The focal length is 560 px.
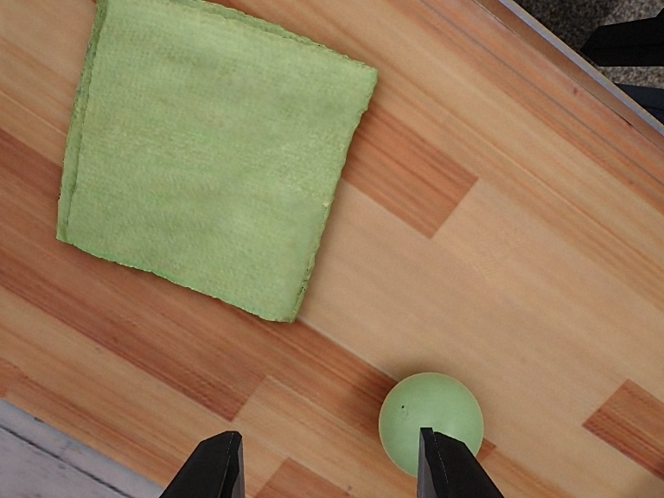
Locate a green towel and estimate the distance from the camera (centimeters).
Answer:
[229,108], 20.3 centimeters

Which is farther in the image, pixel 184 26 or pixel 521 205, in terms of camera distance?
pixel 521 205

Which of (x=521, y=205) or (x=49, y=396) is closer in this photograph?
(x=521, y=205)

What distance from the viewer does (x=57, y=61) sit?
20.6 centimetres

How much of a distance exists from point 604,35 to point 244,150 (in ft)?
1.98

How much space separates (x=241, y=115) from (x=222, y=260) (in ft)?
0.18

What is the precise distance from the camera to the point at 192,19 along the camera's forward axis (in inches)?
7.61

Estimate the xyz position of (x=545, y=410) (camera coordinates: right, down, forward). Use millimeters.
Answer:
(94, 71, 247)

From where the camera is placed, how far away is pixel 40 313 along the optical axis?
237 mm

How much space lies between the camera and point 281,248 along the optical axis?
0.713 ft

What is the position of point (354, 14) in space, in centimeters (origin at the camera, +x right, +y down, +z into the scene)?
(0.8, -8.3, 19.9)

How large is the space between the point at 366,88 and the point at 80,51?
105 millimetres

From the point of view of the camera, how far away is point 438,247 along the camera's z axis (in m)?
0.23

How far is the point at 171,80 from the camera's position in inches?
7.86

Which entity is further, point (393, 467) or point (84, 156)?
point (393, 467)

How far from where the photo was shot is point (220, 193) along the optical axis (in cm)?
21.2

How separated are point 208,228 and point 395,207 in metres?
0.07

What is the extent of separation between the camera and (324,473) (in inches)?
10.21
